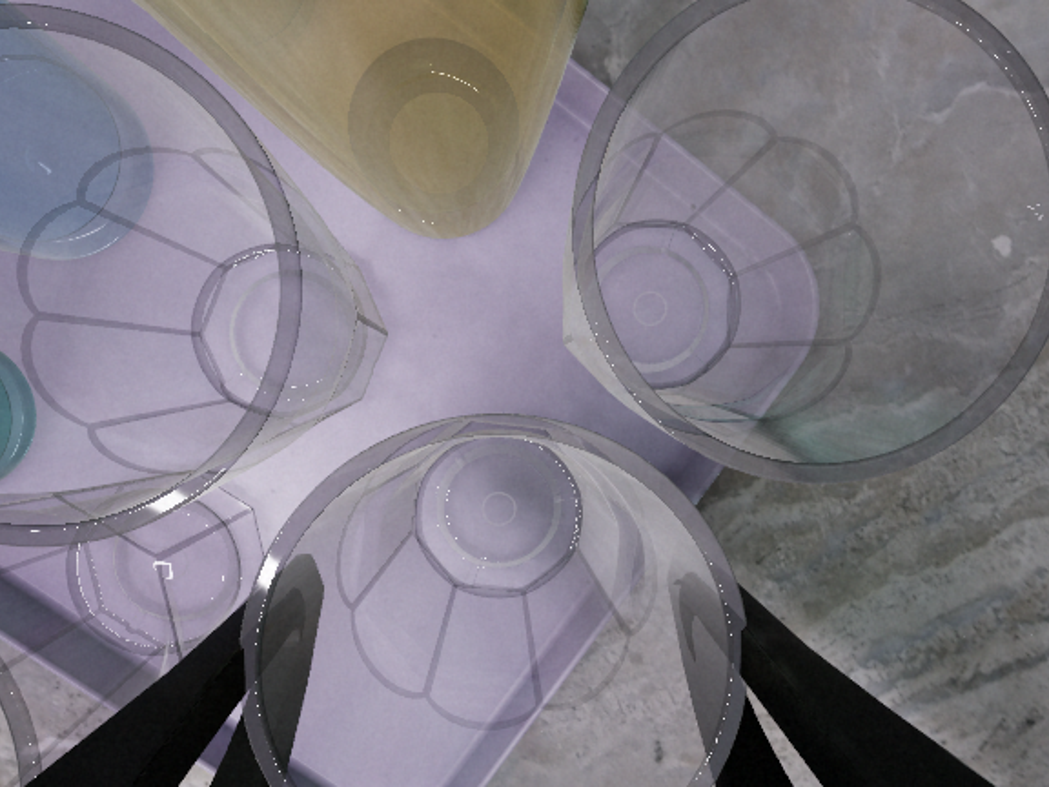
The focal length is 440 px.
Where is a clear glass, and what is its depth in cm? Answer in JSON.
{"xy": [10, 332], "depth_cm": 9.8}
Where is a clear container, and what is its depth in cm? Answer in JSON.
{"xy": [771, 197], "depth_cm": 12.0}
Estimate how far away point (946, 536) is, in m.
0.173
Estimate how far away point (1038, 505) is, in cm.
17.4
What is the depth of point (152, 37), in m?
0.153
